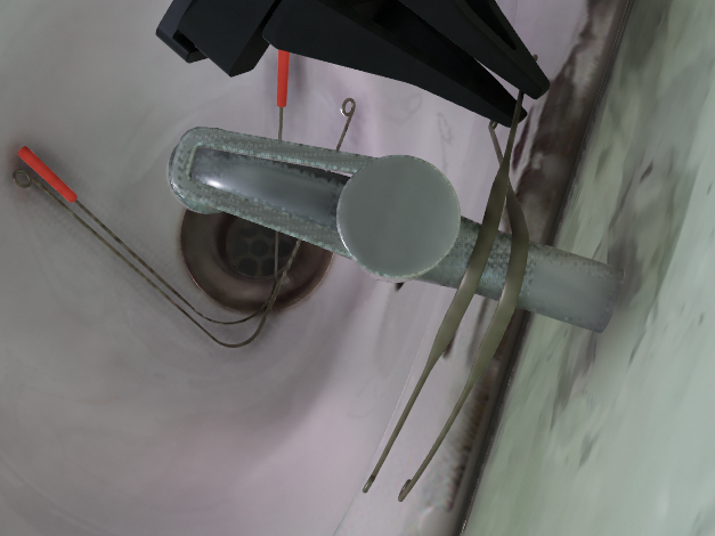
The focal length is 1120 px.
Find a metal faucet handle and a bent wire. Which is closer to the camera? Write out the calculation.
Metal faucet handle: pixel (390, 204), depth ≈ 21.7 cm
Bent wire: pixel (120, 256), depth ≈ 51.8 cm
Compare the depths: 21.7 < 51.8
Answer: metal faucet handle
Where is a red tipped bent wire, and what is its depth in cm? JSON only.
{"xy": [58, 187], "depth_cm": 50.8}
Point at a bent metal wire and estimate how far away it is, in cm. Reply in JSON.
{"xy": [488, 228], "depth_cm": 26.1}
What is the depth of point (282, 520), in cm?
41.9
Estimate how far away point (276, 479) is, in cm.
44.4
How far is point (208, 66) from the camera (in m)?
0.55
